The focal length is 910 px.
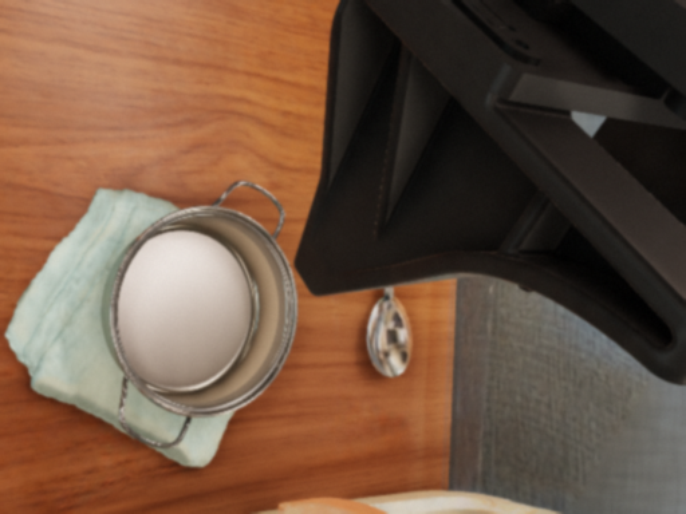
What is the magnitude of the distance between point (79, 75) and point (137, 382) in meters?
0.147

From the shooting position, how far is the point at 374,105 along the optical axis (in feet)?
0.637

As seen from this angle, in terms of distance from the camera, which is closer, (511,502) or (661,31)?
(661,31)

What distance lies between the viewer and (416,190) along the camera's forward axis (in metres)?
0.184

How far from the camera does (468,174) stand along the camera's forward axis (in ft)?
0.561

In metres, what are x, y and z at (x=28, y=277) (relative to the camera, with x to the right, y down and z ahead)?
(-0.143, 0.009, 0.412)

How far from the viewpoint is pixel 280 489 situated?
1.619 ft

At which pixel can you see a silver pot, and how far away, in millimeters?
(211, 352), 458 millimeters

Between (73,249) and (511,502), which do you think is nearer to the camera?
(73,249)

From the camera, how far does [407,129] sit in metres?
0.174

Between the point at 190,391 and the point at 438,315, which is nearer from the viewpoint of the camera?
the point at 190,391

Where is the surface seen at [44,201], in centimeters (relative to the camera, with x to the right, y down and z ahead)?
(-13.7, -2.6, 41.7)

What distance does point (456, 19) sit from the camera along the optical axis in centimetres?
14.9

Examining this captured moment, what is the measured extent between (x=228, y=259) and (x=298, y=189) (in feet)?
0.209

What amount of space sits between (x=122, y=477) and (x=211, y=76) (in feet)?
0.677

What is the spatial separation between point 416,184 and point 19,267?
278mm

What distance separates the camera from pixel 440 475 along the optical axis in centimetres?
56.5

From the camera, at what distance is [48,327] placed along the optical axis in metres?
0.413
